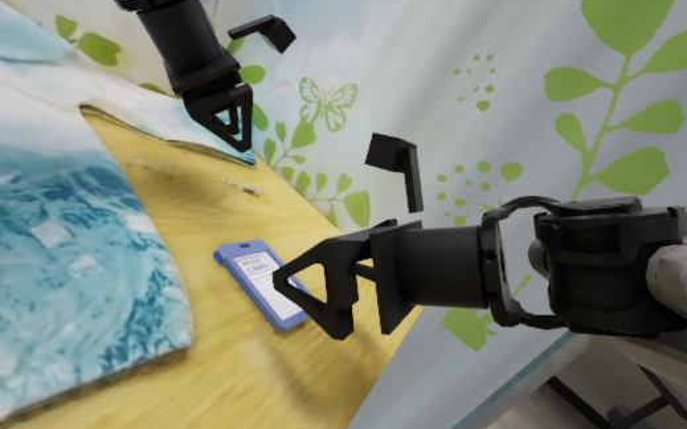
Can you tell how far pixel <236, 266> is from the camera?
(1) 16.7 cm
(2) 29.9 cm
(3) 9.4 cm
(2)
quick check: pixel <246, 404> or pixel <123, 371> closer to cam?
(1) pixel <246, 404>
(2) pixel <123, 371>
(2)
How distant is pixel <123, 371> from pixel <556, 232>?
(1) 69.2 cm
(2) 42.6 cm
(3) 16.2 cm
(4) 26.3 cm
(4)
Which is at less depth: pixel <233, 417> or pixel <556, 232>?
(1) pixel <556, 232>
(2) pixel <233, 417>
(1)
